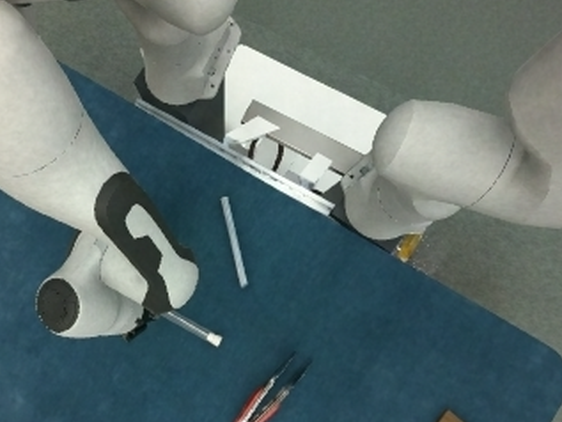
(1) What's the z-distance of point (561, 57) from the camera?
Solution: 42.2 cm
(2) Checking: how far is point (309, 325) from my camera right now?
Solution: 87.5 cm
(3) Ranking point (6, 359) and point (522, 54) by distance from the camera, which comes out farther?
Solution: Point (522, 54)
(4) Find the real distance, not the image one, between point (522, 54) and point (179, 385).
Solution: 171.2 cm
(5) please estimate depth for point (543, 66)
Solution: 43.9 cm
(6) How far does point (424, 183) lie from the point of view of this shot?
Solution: 56.5 cm
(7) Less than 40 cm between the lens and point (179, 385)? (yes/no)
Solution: No
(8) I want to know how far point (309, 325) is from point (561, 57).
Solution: 59.9 cm
